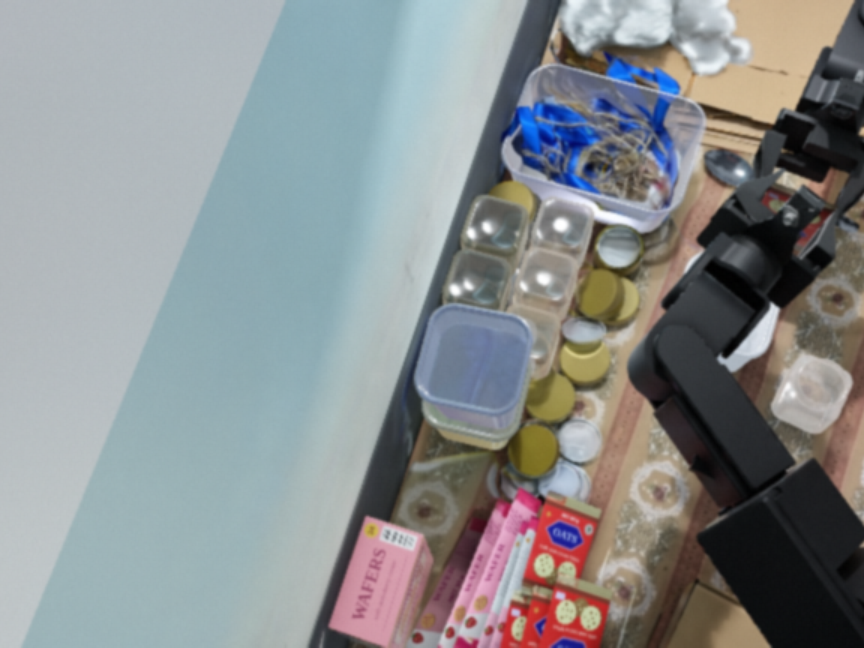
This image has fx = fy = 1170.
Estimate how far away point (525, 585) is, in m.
1.239
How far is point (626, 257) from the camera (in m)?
1.359
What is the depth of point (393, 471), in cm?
125.3
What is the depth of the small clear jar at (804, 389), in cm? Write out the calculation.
True size ≈ 6.9 cm
Edge pixels: (783, 379), (842, 407)
Size in the image = √((842 − 783)² + (407 − 379)²) = 65 px
Depth = focal length × true size / size in the image = 1170 × 6.9 / 65 = 124.2 cm
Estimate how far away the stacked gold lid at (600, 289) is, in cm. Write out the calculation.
True size ≈ 6.0 cm
Edge pixels: (600, 268), (600, 319)
Size in the image = 319 − 268 = 51 px
Depth = focal length × true size / size in the image = 1170 × 6.0 / 51 = 137.6 cm
